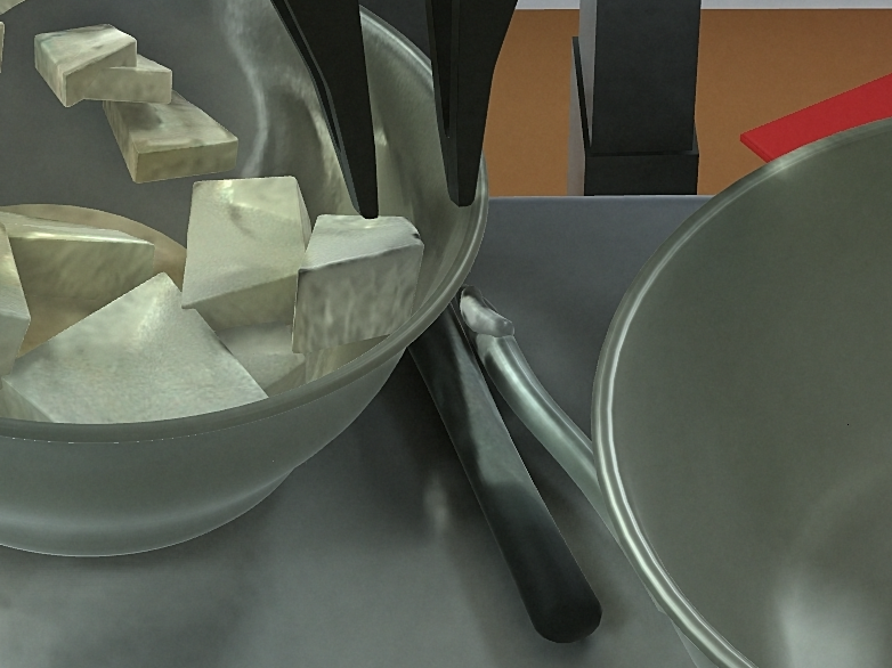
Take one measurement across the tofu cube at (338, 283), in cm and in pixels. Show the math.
Actual span: about 2.6 cm
Endpoints: (296, 280), (414, 290)
Span in the image = sqrt((414 - 296)^2 + (290 - 280)^2) = 118 px
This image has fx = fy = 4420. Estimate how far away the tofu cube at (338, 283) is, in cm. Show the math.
Distance from the camera = focal length * actual span / span in the image = 4420 * 2.6 / 118 = 97.4 cm
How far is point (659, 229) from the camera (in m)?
1.07
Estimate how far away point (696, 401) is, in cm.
96.9
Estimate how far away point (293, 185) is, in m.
1.00
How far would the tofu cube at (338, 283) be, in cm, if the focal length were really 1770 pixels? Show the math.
Distance from the camera = focal length * actual span / span in the image = 1770 * 2.6 / 118 = 39.0 cm
